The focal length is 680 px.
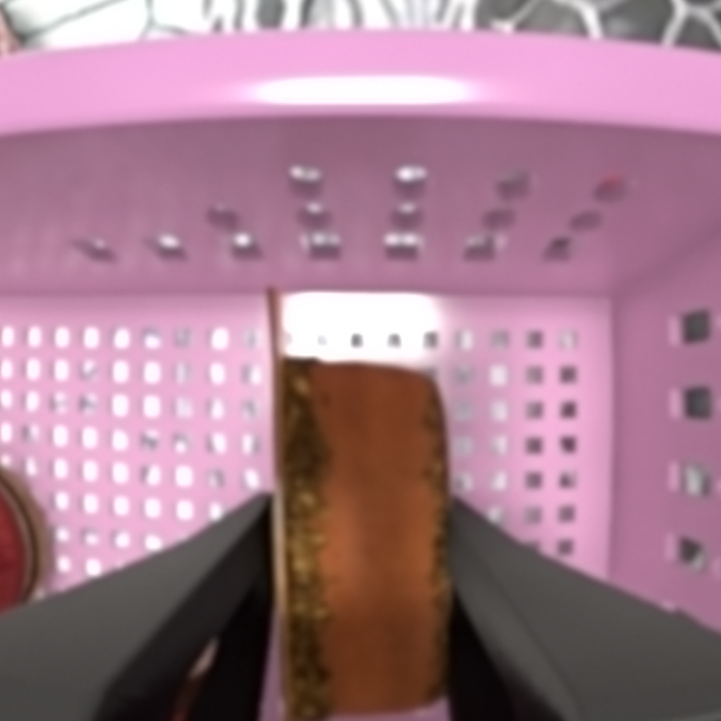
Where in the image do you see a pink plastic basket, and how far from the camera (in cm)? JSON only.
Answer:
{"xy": [680, 200], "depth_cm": 10.2}

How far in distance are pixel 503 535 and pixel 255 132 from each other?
6.2cm

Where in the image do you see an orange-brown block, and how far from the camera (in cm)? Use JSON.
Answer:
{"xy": [330, 417], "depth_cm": 10.2}

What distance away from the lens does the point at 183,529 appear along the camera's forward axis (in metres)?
0.170

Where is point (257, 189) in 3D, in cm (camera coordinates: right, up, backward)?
(-1.6, 2.6, -10.3)

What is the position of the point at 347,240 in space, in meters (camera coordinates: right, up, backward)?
(-0.003, 0.023, -0.129)

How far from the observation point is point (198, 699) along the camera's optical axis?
93 mm

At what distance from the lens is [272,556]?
0.114 meters

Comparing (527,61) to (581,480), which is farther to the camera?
(581,480)

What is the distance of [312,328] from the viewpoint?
17.2cm

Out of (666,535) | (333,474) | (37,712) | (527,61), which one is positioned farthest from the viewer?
(666,535)

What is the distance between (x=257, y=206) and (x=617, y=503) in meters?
0.117

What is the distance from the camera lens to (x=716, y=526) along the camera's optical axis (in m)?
0.118

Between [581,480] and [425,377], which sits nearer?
[425,377]

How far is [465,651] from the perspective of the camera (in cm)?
9.9

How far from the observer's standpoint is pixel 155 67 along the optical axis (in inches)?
3.05

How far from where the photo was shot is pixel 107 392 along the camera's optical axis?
0.172 metres

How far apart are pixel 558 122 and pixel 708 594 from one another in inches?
3.81

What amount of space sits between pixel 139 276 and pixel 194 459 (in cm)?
4.9
